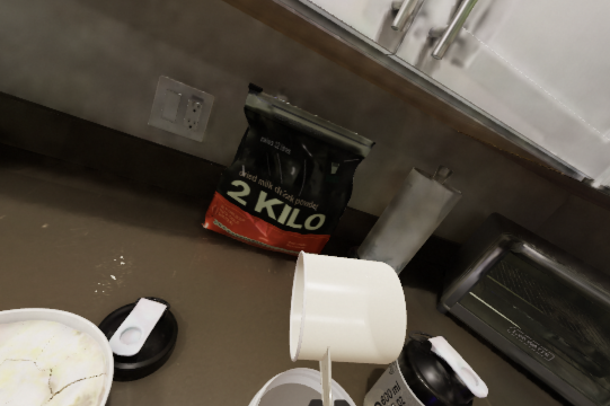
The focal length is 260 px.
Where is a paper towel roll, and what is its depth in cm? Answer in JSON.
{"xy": [386, 245], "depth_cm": 65.4}
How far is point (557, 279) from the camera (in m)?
0.560
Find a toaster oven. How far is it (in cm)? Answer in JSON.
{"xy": [582, 354], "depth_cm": 55.7}
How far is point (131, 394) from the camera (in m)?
0.292
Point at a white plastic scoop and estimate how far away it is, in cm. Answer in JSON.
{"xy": [369, 327], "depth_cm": 10.1}
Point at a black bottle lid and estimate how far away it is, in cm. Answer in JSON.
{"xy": [135, 335], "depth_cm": 30.2}
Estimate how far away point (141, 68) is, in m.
0.528
